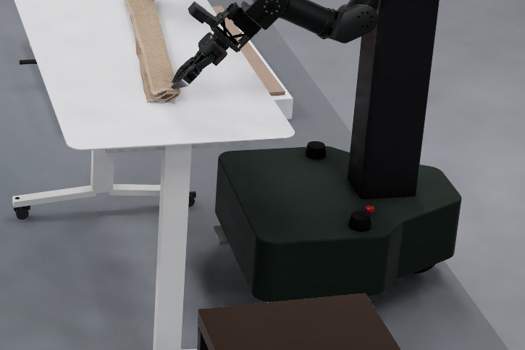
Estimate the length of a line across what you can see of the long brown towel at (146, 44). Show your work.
True size ≈ 8.6 cm
Edges: (136, 47), (164, 40)
Size in pixels = √((164 − 136)² + (47 − 40)²) = 29 px
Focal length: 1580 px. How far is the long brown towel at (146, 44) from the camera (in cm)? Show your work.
Distance = focal length × true size ÷ size in pixels = 1580 × 8.6 ÷ 29 = 468.6 cm
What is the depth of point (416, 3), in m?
4.527
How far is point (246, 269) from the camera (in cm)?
466.9
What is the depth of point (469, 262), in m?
5.095
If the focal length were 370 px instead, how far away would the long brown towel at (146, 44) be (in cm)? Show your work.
Distance = focal length × true size ÷ size in pixels = 370 × 8.6 ÷ 29 = 109.7 cm
